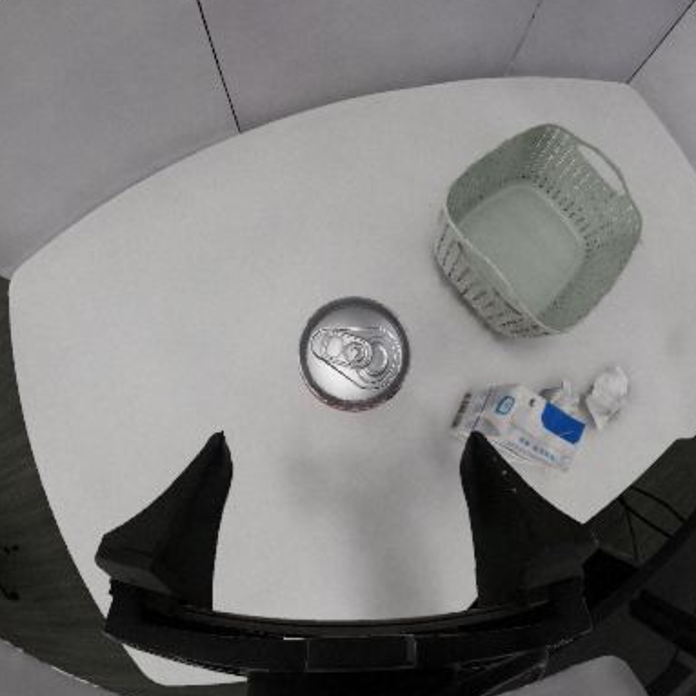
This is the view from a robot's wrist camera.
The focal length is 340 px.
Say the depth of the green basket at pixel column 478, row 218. 12.9 in
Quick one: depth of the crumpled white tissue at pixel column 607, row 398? 11.2 in
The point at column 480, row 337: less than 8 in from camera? no
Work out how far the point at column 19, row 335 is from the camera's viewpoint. 11.9 in
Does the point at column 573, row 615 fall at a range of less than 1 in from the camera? no
